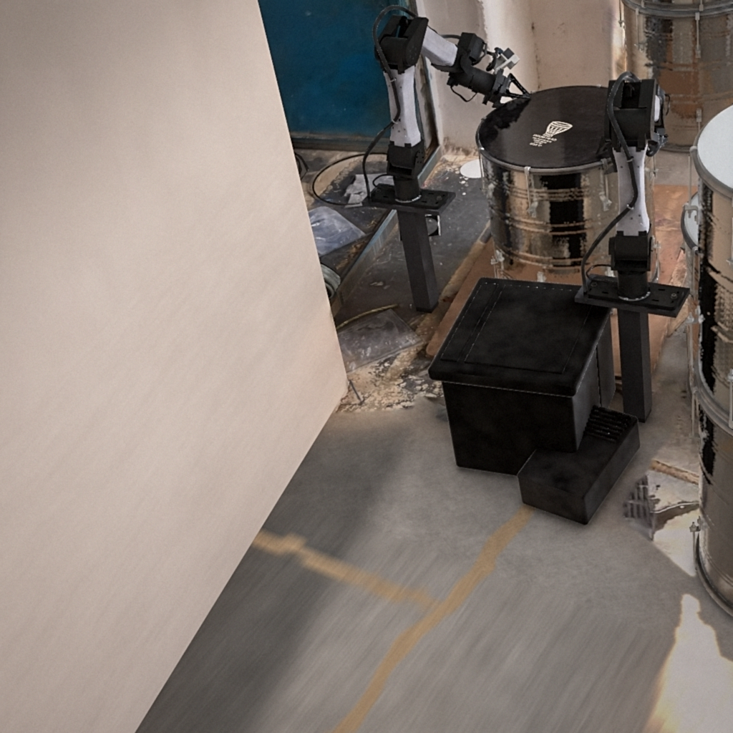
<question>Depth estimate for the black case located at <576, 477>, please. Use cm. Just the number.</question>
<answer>256</answer>
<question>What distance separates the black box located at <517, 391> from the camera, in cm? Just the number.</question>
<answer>256</answer>
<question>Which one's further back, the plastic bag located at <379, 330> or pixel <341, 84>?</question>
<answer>pixel <341, 84></answer>
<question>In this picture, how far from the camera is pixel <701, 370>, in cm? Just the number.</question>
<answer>214</answer>
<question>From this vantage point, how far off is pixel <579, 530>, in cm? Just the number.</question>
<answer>257</answer>
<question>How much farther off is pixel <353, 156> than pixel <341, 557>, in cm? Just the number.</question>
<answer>143</answer>
